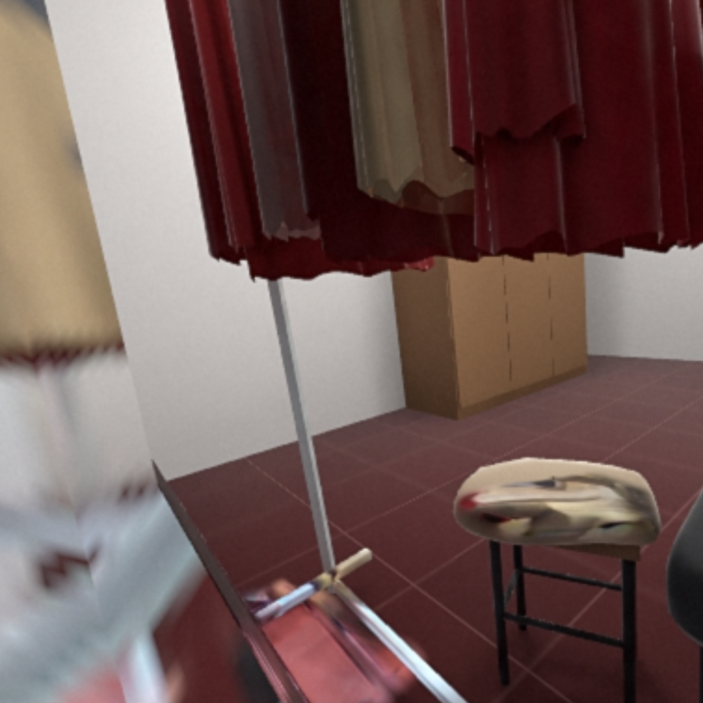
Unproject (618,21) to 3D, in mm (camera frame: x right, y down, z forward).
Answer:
(191, -232, 273)

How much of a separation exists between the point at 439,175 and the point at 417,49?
3.82 inches

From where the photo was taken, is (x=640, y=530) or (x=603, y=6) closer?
(x=603, y=6)

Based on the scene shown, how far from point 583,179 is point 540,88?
0.075 metres

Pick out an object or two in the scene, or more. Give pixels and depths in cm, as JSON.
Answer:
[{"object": "beige cushion", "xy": [521, 490], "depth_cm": 71.5}, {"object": "stool", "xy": [627, 592], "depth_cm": 62.4}]

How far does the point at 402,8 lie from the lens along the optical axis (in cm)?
34.4

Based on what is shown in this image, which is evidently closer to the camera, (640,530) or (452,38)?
(452,38)

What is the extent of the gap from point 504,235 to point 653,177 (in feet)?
0.448

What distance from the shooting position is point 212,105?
2.191ft

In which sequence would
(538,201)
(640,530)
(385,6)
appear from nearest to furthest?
(538,201) < (385,6) < (640,530)

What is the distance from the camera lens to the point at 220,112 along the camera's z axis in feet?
2.179

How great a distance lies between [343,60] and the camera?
0.450m

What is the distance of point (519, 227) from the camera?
270mm

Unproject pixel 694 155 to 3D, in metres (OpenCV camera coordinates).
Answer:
(0.342, -0.196, 0.363)

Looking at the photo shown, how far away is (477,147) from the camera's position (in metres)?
0.308

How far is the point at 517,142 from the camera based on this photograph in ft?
0.859

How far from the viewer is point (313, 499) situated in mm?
1171

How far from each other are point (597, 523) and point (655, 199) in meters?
0.526
